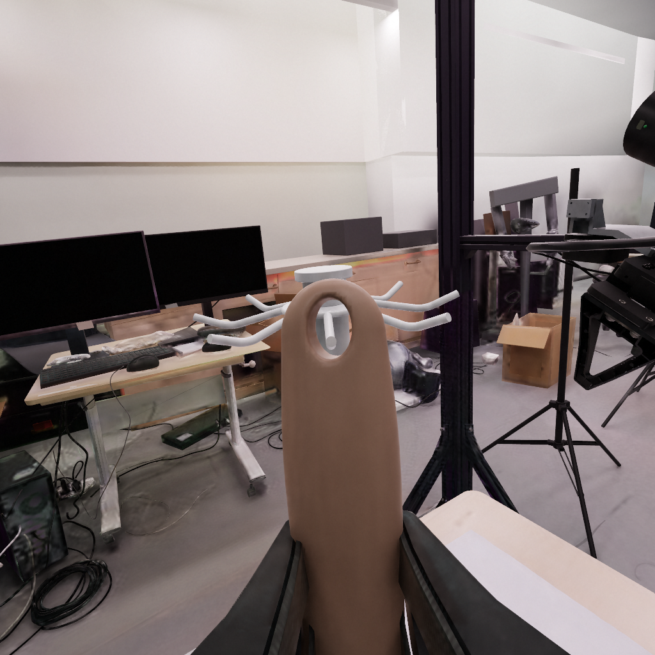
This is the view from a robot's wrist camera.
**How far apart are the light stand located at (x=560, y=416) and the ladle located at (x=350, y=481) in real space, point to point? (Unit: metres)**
1.717 m

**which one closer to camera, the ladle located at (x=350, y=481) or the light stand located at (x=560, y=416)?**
the ladle

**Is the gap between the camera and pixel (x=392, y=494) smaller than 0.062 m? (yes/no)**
no

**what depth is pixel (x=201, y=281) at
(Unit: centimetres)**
180.1 cm

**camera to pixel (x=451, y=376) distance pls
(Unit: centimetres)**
140.1 cm

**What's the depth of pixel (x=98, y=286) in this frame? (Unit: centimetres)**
157.4 cm

